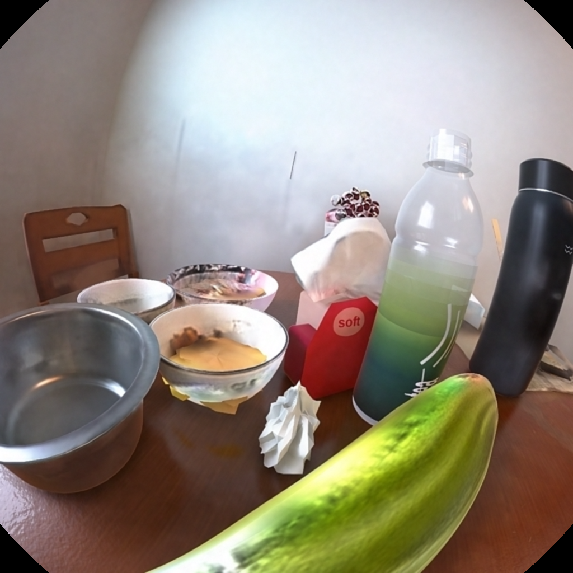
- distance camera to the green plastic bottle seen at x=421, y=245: 0.148 m.
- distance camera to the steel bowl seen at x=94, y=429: 0.075 m.
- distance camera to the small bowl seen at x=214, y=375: 0.144 m.
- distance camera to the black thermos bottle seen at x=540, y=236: 0.173 m.
